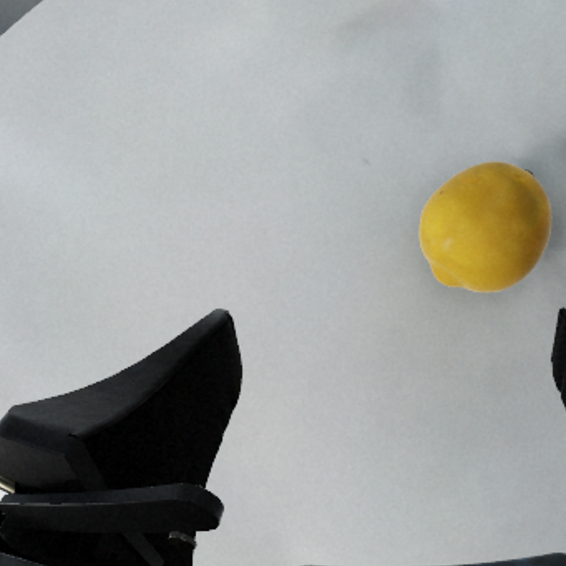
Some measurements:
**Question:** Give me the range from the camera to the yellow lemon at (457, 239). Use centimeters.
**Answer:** 17.2

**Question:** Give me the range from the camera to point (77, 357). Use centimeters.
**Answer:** 28.1

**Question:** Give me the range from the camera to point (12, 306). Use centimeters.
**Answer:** 30.5

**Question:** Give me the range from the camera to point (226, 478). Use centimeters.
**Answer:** 24.4

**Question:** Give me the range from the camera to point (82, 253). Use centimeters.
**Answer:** 29.0

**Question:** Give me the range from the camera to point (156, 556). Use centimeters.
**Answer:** 7.8

